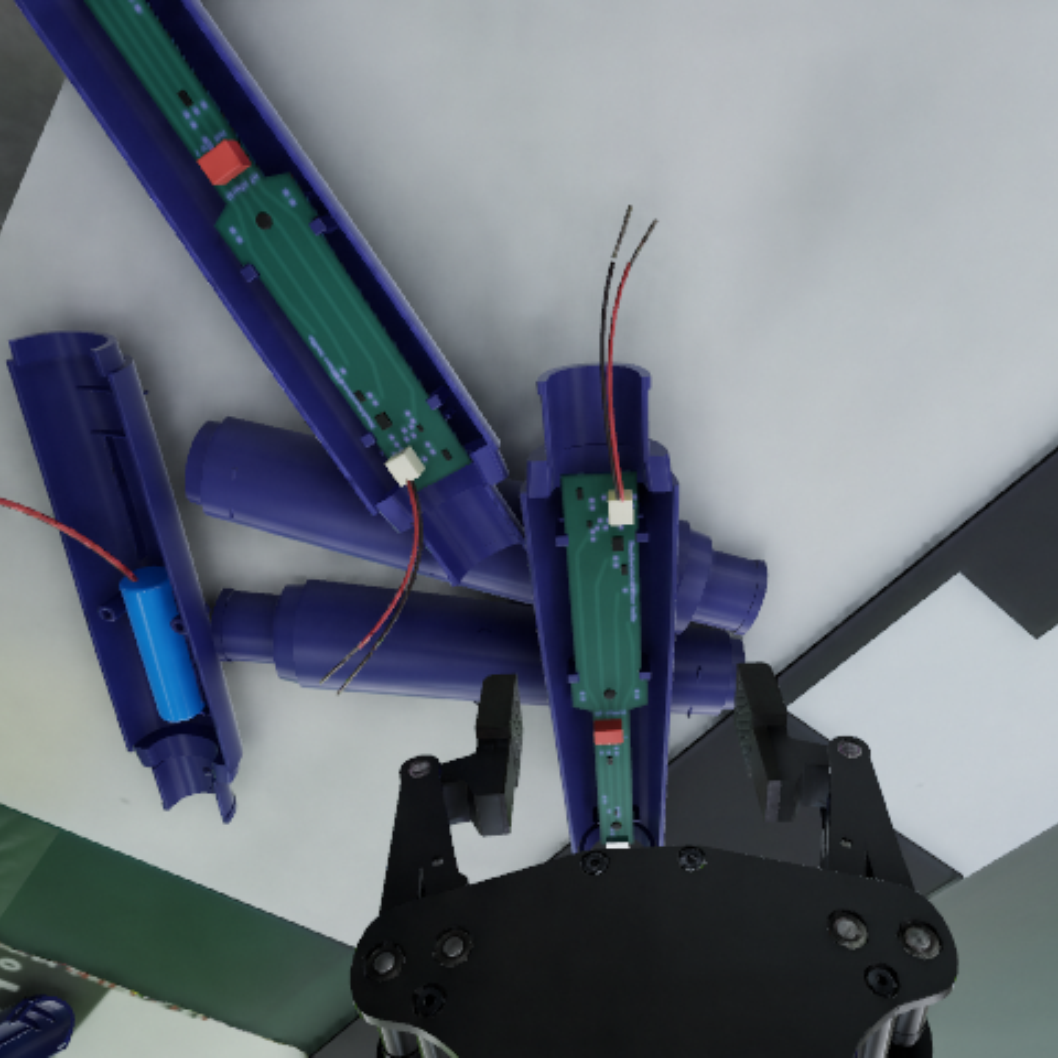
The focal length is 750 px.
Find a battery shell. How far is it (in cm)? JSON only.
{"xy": [197, 728], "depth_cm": 26.1}
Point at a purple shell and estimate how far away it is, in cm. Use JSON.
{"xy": [428, 446], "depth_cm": 19.1}
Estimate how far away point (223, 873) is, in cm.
30.9
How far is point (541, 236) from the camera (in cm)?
18.7
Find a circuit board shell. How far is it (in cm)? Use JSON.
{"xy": [618, 554], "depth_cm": 19.8}
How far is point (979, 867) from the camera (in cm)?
30.4
